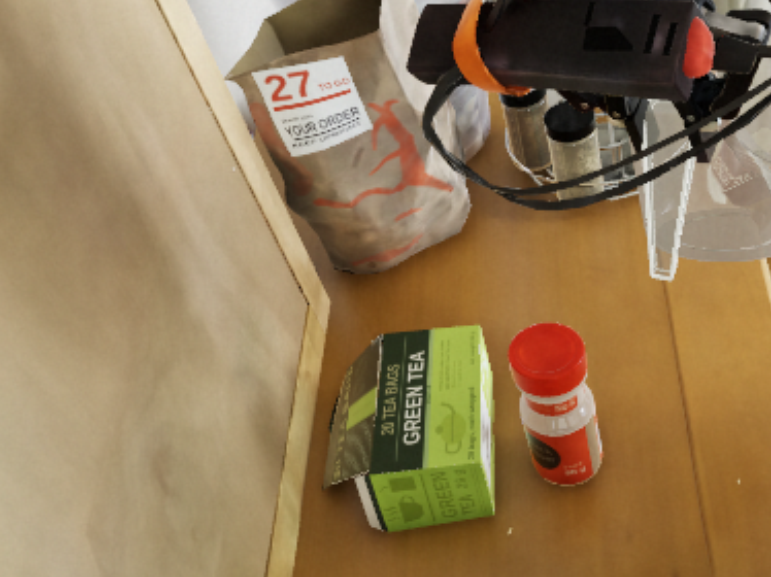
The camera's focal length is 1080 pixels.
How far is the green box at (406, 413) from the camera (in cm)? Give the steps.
True size ≈ 15.5 cm
Edges: (404, 331), (410, 529)
Size in the image = √((410 - 404)² + (529 - 331)²) = 198 px
Depth = focal length × true size / size in the image = 1080 × 15.5 / 198 = 84.5 cm
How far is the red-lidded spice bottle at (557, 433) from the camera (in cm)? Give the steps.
True size ≈ 5.1 cm
Edges: (527, 440), (597, 425)
Size in the image = √((597 - 527)² + (440 - 425)²) = 72 px
Depth = focal length × true size / size in the image = 1080 × 5.1 / 72 = 76.5 cm
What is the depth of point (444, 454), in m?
0.777
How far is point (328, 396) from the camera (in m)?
0.930
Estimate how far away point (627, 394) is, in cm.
85.9
